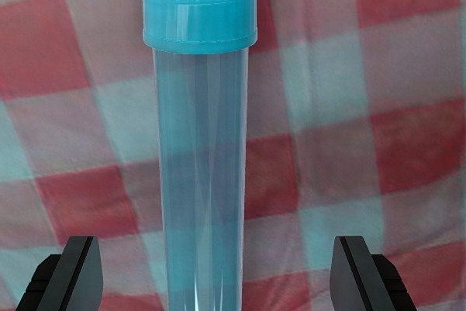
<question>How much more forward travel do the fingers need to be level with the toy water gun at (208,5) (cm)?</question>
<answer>Approximately 0.8 centimetres.</answer>
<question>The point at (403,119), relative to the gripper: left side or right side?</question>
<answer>Right.</answer>
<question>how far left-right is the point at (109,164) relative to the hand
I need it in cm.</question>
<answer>3.8 centimetres to the left.</answer>
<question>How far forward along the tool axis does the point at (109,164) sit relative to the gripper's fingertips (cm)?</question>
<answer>Approximately 4.2 centimetres.</answer>
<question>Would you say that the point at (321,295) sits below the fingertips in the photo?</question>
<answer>Yes.</answer>
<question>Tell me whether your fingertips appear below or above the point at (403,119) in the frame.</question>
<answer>Below.</answer>
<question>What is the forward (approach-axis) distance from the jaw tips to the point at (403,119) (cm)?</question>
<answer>Approximately 4.2 centimetres.</answer>
